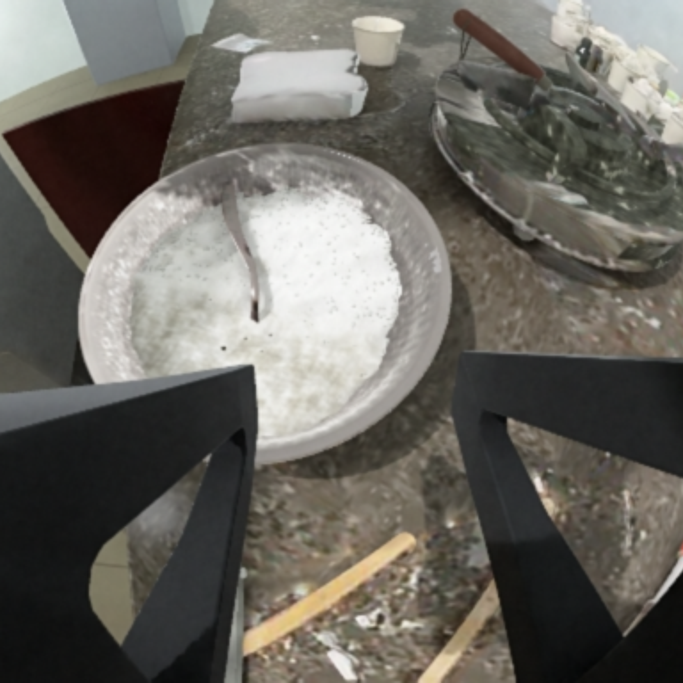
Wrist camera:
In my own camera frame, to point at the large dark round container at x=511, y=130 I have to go up.
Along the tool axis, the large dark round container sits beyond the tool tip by 7.1 inches.
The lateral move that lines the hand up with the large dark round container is 4.7 inches right.
